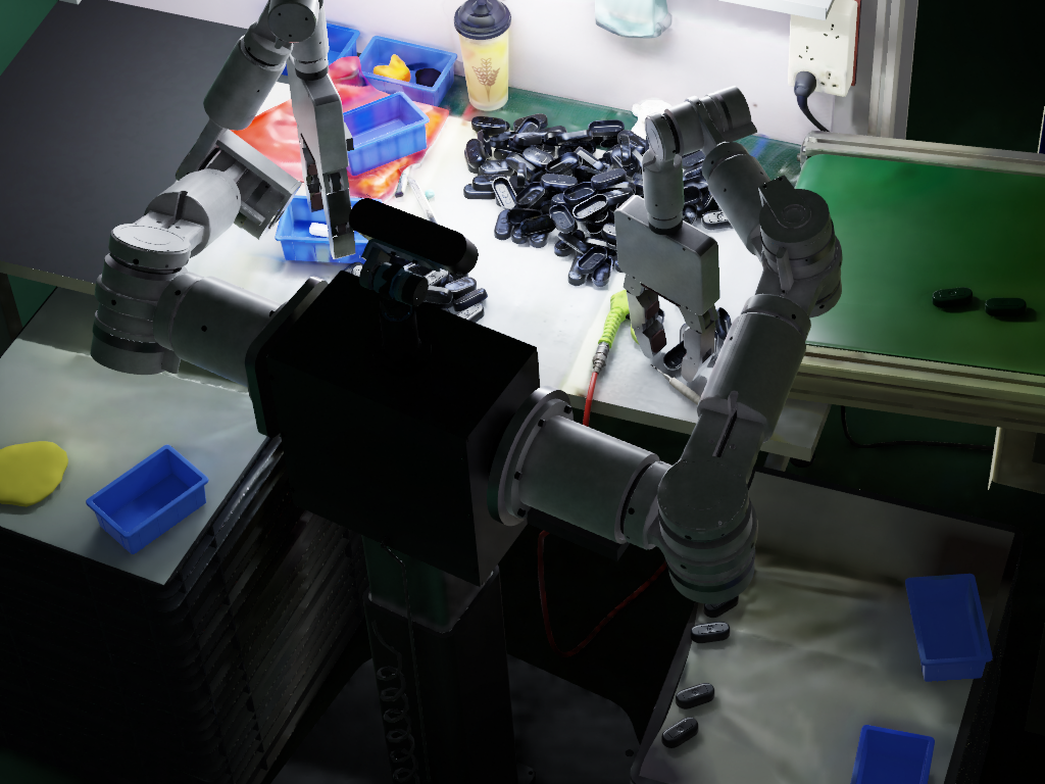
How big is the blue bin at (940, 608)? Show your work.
True size ≈ 15.4 cm
Opposite edges: (940, 575), (960, 679)
Size in the image = sqrt((960 - 940)^2 + (679 - 575)^2) = 106 px
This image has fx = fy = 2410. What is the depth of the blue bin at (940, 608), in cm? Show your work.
Distance from the camera = focal length * true size / size in the image = 2410 * 15.4 / 106 = 350.1 cm
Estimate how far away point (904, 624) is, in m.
3.439
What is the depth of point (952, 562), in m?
3.508
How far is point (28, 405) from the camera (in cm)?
363.5
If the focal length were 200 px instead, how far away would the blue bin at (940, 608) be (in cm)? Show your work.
Distance from the camera = focal length * true size / size in the image = 200 * 15.4 / 106 = 29.1 cm
